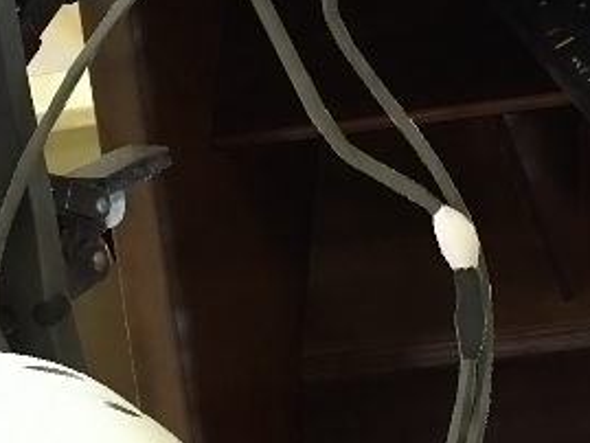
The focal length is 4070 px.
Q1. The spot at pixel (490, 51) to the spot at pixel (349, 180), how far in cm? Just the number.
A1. 17

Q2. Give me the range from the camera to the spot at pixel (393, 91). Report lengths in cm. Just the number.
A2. 163

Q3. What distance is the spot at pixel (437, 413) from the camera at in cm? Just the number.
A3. 170

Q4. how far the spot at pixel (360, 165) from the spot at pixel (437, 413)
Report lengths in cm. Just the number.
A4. 45

